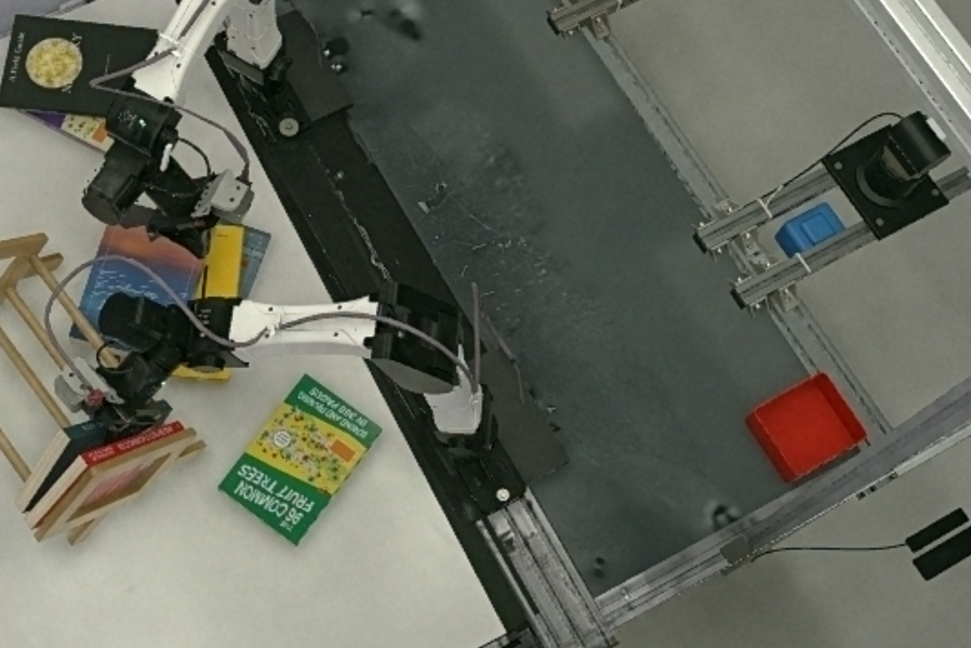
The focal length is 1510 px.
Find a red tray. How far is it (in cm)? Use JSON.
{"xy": [810, 421], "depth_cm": 207.5}
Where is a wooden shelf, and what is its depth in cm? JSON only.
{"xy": [26, 244], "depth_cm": 201.0}
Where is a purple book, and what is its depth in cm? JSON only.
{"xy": [79, 128], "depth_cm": 220.7}
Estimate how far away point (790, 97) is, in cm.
313.2
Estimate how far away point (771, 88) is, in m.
3.139
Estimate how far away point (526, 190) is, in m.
2.203
